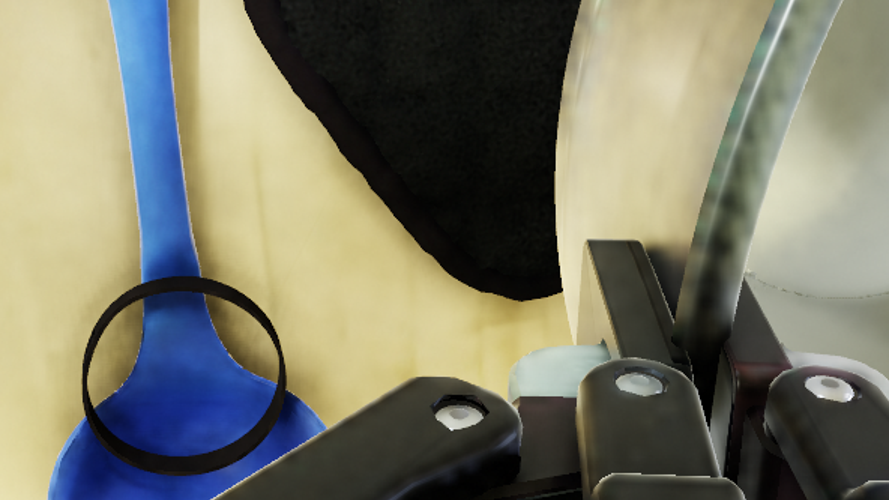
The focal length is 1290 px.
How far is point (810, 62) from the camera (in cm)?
13.0
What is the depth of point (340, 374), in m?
0.430
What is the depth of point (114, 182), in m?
0.385
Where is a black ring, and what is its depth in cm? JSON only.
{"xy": [155, 466], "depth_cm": 38.8}
